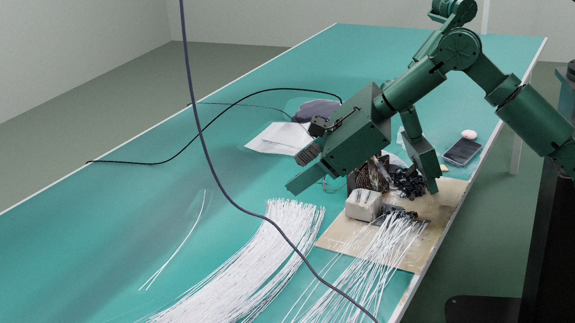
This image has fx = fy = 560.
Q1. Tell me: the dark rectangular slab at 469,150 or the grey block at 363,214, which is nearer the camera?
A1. The grey block.

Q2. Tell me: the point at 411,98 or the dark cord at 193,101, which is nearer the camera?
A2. The point at 411,98.

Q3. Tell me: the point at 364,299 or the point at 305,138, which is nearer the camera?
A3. The point at 364,299.

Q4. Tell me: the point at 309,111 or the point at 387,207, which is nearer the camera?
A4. The point at 387,207.

